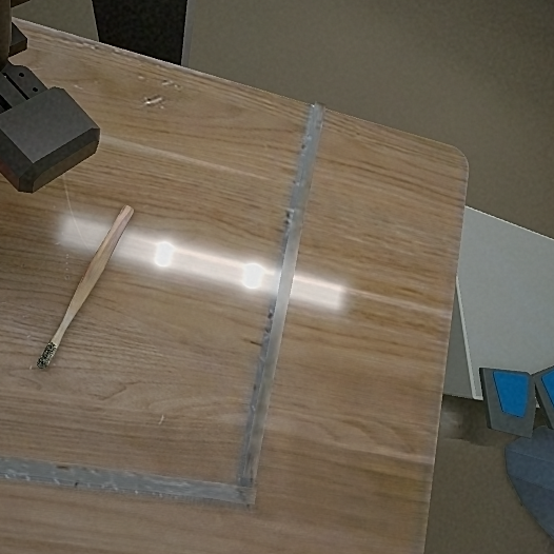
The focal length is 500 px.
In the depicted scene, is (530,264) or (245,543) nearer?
(245,543)

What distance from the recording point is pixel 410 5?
5.659ft

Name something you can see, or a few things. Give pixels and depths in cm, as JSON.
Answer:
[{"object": "wooden toothbrush", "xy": [101, 259], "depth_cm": 52.1}]

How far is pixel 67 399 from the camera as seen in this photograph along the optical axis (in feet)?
1.648

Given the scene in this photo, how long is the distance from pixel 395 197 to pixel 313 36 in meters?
1.212

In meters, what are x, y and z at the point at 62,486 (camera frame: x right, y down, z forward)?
(-0.213, 0.207, 0.491)

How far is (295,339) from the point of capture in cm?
56.8

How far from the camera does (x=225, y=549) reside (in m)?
0.521

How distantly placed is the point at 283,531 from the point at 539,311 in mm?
1081

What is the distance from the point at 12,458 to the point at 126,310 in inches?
7.06

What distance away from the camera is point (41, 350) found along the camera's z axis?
50.2 centimetres

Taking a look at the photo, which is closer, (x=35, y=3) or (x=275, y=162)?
(x=275, y=162)

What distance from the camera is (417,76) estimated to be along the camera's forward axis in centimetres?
169.3

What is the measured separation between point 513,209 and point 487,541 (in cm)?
105.8

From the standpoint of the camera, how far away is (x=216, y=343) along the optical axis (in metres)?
0.546

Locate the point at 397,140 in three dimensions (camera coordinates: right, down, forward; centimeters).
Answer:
(15.4, -17.5, 63.5)

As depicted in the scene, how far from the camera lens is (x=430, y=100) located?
5.550 feet

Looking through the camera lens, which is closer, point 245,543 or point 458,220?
point 245,543
